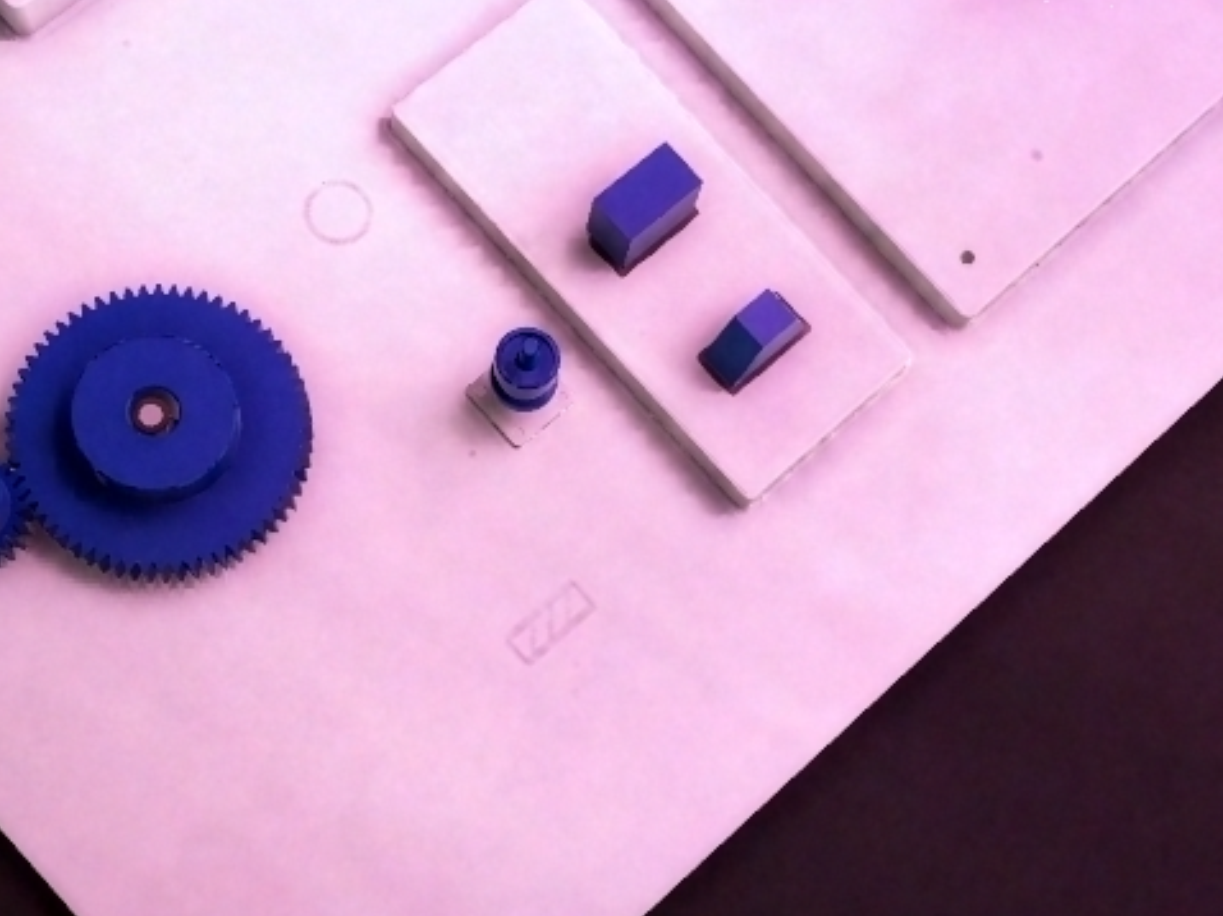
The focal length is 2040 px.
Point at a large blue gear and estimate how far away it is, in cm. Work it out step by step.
Pixel: (101, 374)
Endpoints: (5, 433), (314, 433)
Span in pixels = 314 - 5 = 309 px
True span ≈ 6.2 cm
Depth = focal length * true span / span in pixels = 2040 * 6.2 / 309 = 40.9 cm
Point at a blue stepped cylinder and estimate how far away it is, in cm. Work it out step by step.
Pixel: (530, 369)
Endpoints: (524, 328), (524, 411)
Span in pixels = 411 - 328 = 83 px
True span ≈ 1.8 cm
Depth = focal length * true span / span in pixels = 2040 * 1.8 / 83 = 44.2 cm
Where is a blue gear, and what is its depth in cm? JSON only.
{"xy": [1, 484], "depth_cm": 40.6}
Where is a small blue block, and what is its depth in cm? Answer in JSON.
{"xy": [768, 323], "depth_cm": 42.8}
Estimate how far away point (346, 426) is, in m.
0.438
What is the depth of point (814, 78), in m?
0.460
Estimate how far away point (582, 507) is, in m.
0.441
